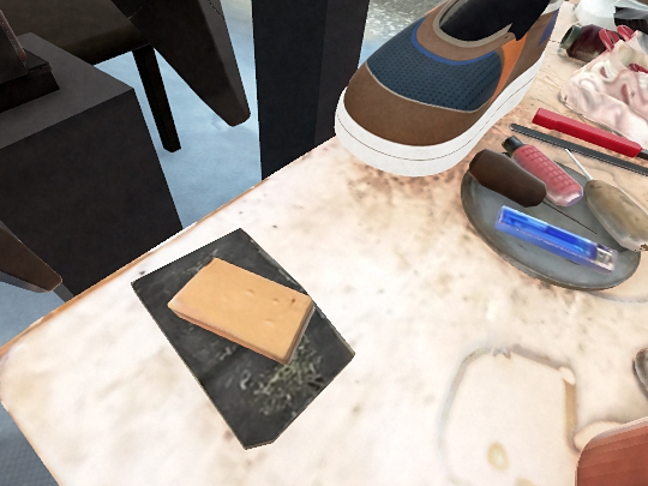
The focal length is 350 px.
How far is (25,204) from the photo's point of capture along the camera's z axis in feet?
0.96

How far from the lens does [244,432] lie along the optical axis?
154 millimetres

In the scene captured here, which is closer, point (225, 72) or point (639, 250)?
point (225, 72)

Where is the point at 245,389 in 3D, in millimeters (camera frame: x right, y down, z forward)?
(-36, 68, 165)

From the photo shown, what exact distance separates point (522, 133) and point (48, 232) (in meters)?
0.45

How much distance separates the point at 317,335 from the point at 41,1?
967 mm

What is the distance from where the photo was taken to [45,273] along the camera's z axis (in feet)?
0.28

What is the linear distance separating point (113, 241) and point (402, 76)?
1.101 ft

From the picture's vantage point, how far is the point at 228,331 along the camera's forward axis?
16.8 cm

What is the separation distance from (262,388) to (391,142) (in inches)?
7.08

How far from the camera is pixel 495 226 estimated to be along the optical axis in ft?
0.80

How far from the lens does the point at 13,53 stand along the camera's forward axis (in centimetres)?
26.4

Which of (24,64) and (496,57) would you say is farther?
(24,64)

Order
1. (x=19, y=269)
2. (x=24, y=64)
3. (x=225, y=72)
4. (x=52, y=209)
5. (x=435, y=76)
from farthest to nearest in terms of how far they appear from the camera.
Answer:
(x=52, y=209)
(x=24, y=64)
(x=435, y=76)
(x=225, y=72)
(x=19, y=269)

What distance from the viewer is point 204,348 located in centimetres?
17.4

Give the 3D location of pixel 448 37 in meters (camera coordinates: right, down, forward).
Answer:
(0.096, -0.158, 0.265)

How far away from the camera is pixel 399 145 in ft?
0.81
